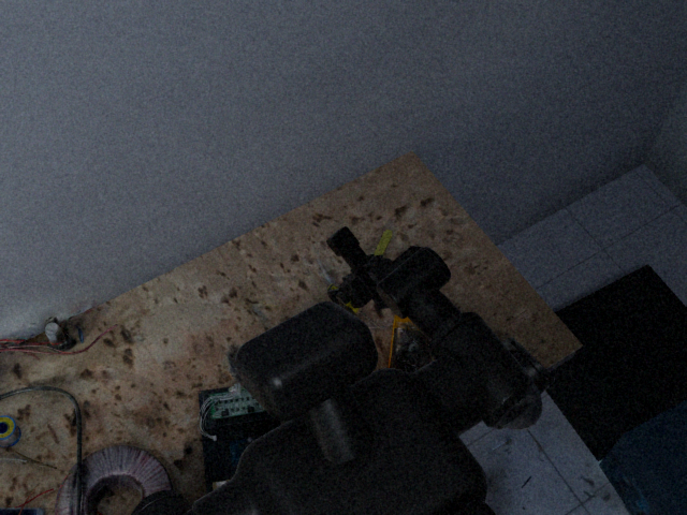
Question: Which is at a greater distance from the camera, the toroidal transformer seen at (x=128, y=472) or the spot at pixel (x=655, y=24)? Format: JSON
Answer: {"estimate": "spot at pixel (x=655, y=24)"}

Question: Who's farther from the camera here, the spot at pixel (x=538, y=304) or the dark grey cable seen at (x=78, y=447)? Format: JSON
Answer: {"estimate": "spot at pixel (x=538, y=304)"}

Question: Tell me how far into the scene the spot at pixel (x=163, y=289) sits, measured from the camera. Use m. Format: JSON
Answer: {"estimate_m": 1.9}

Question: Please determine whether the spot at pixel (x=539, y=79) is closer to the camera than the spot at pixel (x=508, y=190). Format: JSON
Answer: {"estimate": true}

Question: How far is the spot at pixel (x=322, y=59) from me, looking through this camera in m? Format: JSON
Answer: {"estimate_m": 1.7}

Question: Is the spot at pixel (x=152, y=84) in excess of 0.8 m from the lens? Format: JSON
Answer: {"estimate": true}

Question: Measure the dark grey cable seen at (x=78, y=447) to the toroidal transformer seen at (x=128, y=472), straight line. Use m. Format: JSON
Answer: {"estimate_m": 0.1}

